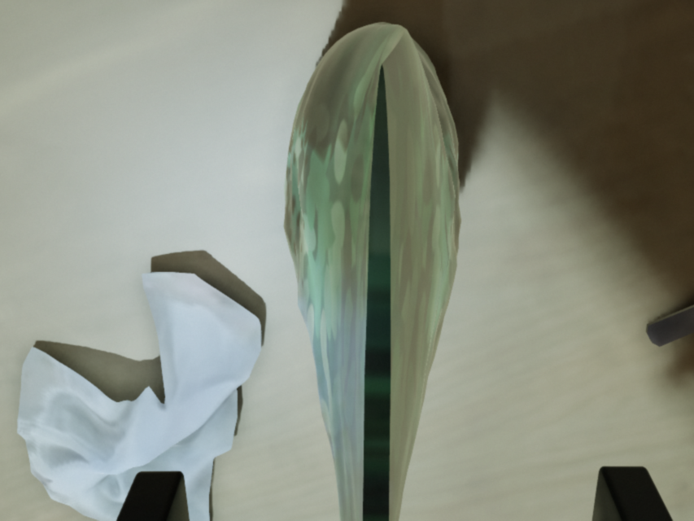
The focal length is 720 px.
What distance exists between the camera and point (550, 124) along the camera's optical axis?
0.940 ft

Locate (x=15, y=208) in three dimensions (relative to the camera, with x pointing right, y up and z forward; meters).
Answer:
(-0.139, 0.022, 0.308)

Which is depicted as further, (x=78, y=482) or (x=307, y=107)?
(x=78, y=482)

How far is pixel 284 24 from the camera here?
27.4 centimetres

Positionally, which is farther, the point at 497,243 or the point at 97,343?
the point at 97,343

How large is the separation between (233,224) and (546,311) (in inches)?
5.65

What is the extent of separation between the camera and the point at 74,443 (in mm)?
341

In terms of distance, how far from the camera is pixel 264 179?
0.982ft

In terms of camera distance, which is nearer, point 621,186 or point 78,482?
point 621,186

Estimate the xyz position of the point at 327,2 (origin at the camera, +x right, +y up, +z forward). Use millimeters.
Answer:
(-7, 97, 270)

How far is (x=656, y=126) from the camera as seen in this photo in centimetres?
28.6

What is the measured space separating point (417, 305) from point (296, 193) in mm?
102

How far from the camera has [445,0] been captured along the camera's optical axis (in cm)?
26.9

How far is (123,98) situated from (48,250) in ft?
0.253

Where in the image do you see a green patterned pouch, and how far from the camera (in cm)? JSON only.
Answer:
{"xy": [354, 186], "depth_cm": 14.4}

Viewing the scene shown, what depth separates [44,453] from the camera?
0.345m

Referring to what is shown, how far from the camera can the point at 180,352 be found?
31.9 cm

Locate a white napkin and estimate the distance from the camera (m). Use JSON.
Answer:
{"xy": [65, 441], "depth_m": 0.342}

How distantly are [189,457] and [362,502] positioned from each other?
0.260 m
